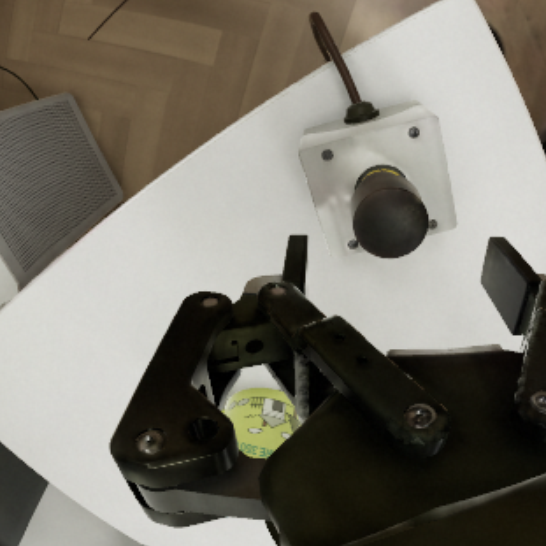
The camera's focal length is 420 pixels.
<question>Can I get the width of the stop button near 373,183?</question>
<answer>Approx. 7.9 cm.</answer>
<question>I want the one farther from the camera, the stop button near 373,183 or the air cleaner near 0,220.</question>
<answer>The air cleaner.</answer>
